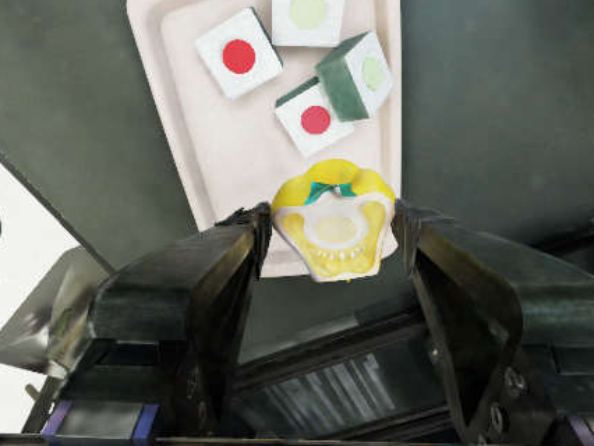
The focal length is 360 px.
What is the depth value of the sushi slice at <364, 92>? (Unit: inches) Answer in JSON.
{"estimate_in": 7.3}

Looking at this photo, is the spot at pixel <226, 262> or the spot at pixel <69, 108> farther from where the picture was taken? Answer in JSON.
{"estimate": "spot at pixel <69, 108>"}

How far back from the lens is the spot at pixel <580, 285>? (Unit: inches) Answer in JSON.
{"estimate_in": 2.7}

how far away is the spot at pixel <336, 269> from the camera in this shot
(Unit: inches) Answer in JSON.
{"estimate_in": 6.6}

